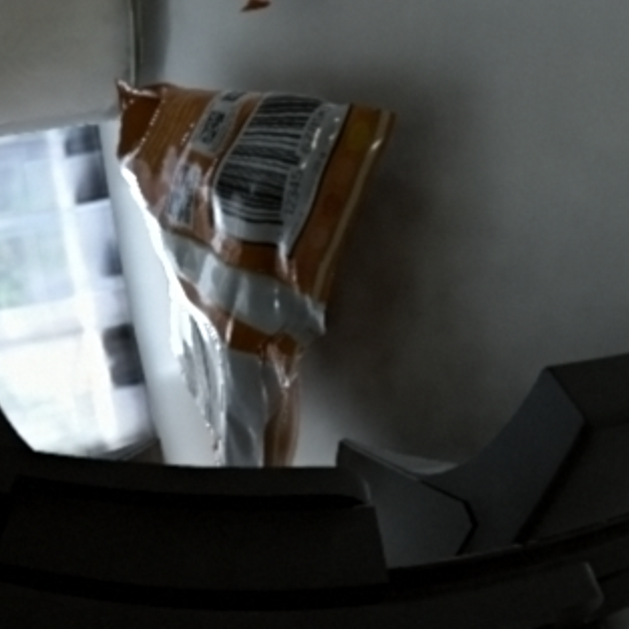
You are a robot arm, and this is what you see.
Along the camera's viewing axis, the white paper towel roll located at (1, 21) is 0.207 m out.
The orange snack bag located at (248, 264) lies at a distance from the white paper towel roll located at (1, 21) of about 0.211 m.
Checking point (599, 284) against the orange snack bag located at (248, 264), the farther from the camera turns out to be the orange snack bag located at (248, 264).
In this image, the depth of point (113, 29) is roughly 0.239 m.
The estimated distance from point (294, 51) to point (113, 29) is 0.156 m.
